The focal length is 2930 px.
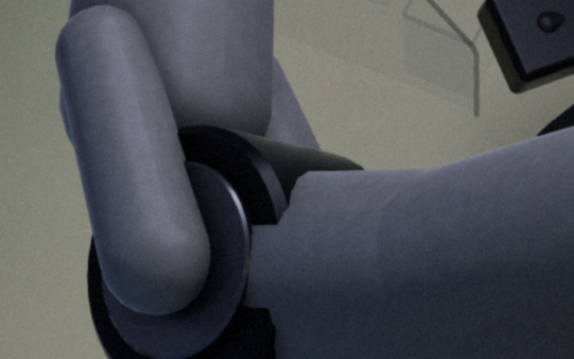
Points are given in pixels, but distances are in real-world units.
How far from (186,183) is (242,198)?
0.020m

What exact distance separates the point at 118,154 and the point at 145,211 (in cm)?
2.4

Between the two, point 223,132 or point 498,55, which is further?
point 498,55

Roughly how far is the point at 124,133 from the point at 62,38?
47 mm

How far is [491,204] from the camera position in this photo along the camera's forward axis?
33.16 inches

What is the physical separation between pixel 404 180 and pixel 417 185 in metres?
0.011

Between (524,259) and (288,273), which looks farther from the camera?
(288,273)

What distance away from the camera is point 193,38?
949 mm

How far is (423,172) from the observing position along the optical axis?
883mm

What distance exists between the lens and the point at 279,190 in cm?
90.4

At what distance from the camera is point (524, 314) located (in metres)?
0.835

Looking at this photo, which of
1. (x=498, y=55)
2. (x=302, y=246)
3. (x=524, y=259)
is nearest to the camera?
(x=524, y=259)

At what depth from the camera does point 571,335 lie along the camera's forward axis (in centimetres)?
82.9

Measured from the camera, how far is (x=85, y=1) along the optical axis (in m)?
0.965

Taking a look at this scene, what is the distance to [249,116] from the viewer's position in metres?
0.961

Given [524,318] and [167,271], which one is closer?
[524,318]

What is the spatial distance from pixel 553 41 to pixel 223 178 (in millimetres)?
375

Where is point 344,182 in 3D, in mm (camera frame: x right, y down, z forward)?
(18, 1, 899)

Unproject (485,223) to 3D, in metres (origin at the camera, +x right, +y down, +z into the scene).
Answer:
(0.057, 0.013, 0.841)

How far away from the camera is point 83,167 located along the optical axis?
3.037 ft

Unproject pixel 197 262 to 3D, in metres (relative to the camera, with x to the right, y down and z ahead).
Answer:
(-0.027, 0.026, 0.904)

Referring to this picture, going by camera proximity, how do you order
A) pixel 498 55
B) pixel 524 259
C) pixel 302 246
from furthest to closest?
pixel 498 55, pixel 302 246, pixel 524 259

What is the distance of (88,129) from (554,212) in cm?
17.3
